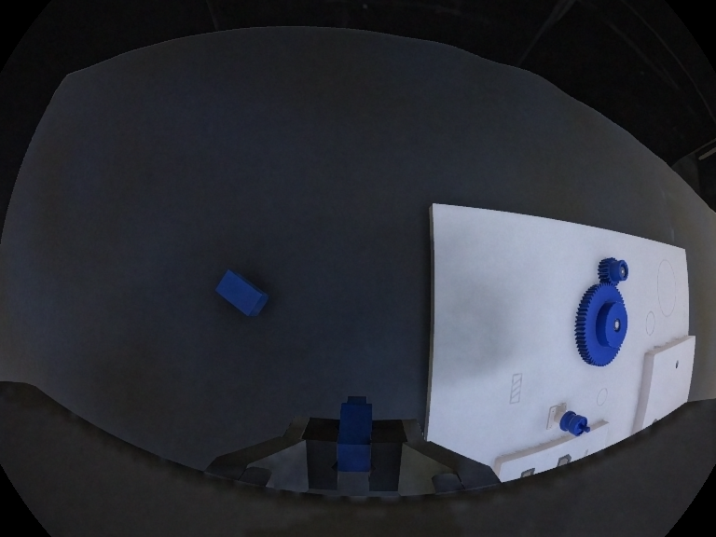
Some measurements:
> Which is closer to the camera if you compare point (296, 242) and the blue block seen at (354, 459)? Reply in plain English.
Closer: the blue block seen at (354, 459)
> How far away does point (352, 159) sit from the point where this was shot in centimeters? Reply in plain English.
I'd estimate 16.3 centimeters.
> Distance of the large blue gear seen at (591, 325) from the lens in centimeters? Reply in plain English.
It's 14.5 centimeters away.
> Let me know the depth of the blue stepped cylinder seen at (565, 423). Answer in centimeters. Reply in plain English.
It's about 12.9 centimeters away.
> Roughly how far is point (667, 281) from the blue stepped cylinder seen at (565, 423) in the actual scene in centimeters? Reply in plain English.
The distance is about 22.3 centimeters.
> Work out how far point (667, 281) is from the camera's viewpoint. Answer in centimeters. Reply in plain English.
Close to 17.1 centimeters.
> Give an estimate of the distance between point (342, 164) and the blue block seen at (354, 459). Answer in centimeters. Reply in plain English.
~15.1 centimeters
